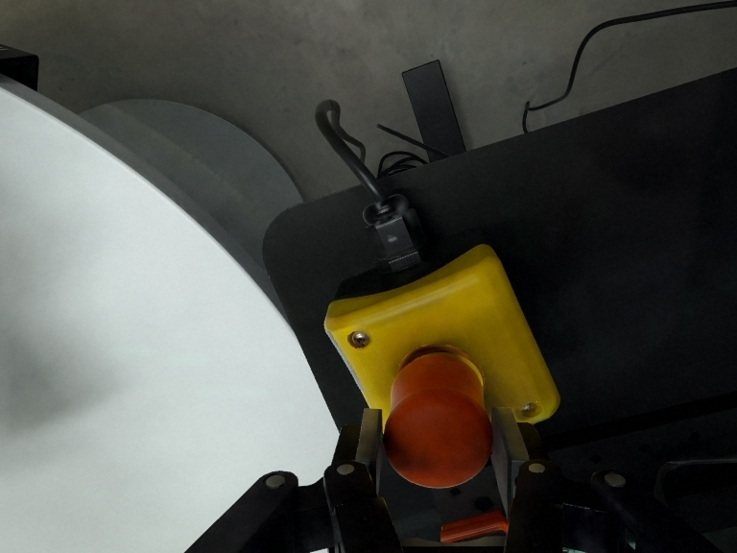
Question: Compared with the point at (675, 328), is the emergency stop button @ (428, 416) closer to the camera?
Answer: Yep.

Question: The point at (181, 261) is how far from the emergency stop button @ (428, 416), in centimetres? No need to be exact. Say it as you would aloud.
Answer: Thirty-one centimetres.

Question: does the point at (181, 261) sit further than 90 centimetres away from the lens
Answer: Nope.

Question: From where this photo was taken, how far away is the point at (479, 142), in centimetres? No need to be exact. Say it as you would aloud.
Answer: One hundred nine centimetres.

